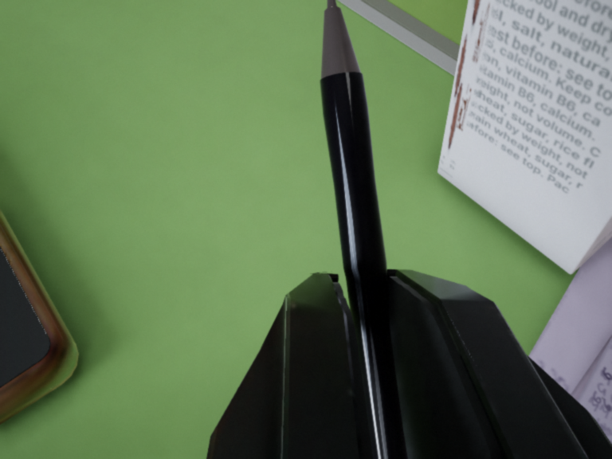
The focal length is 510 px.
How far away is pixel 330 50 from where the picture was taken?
0.290 ft

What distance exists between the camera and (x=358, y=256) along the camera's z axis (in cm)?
8.9

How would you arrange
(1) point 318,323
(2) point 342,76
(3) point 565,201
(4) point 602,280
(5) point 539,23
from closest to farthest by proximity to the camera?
(1) point 318,323 < (2) point 342,76 < (5) point 539,23 < (3) point 565,201 < (4) point 602,280

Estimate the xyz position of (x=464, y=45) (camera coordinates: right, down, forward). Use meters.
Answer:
(0.053, -0.062, 0.171)

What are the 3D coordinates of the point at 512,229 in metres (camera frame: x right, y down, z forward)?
(0.085, 0.000, 0.208)

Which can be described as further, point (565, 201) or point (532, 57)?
point (565, 201)

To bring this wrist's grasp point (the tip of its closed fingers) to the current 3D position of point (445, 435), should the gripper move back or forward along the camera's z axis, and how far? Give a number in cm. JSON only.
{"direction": "back", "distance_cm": 3.8}

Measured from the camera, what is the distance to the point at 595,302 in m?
0.192

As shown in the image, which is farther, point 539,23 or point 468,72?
point 468,72

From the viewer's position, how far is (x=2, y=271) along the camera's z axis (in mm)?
200

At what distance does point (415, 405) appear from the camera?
0.235ft

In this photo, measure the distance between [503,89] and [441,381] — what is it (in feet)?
0.448

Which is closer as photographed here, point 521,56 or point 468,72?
point 521,56

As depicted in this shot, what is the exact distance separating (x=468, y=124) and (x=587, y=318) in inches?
3.34

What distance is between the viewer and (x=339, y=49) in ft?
0.289

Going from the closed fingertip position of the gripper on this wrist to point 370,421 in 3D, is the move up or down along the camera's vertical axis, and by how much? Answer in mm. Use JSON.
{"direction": "down", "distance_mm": 25}

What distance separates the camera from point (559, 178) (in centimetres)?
17.2

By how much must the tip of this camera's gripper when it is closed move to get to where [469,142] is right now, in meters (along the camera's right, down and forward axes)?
(0.052, -0.044, 0.102)

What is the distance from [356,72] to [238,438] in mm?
62

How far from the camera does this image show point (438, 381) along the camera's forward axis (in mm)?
61

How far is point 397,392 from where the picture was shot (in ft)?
0.301

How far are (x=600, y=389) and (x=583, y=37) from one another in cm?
11.5

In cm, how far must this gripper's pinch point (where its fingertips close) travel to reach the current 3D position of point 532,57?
10.1

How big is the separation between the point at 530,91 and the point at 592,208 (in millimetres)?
44

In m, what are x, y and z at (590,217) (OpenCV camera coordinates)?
(0.096, -0.004, 0.171)

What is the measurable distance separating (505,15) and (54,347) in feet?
0.614

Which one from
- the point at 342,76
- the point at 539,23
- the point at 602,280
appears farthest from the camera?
the point at 602,280
